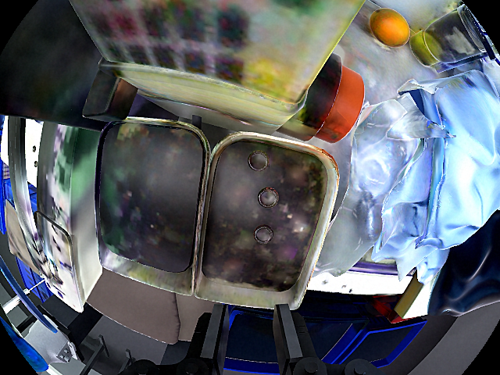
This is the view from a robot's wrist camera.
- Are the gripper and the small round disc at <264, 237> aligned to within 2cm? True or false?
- false
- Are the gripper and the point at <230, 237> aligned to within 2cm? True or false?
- false
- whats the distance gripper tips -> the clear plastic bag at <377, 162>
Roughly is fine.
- approx. 20cm
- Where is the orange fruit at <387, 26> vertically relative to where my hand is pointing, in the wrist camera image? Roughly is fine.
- up by 28cm
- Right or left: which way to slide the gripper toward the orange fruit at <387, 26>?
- right
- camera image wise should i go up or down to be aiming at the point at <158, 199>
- up
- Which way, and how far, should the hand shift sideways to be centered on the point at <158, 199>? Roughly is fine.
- left by 6cm
